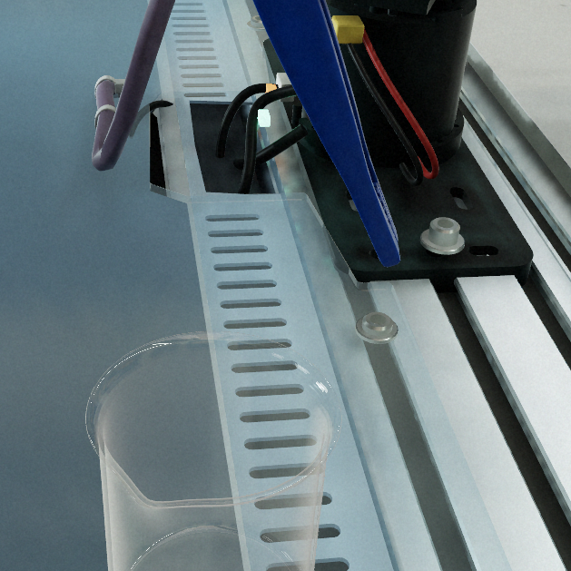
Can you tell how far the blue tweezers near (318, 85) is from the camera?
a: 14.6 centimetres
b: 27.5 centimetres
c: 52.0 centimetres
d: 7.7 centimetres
a
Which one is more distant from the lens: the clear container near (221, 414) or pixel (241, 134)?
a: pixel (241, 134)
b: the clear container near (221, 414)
a
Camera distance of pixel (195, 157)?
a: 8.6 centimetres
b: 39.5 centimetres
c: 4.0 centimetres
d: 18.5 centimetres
b
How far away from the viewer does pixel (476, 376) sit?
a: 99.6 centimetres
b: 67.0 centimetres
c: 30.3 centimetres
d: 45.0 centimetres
c
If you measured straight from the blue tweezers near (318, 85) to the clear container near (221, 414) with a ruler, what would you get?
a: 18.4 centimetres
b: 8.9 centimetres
b
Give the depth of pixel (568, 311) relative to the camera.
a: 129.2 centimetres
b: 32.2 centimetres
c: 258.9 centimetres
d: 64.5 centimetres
b
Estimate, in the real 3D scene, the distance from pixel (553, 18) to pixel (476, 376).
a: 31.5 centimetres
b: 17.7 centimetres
a
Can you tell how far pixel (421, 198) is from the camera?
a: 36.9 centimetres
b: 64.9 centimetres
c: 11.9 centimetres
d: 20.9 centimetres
a
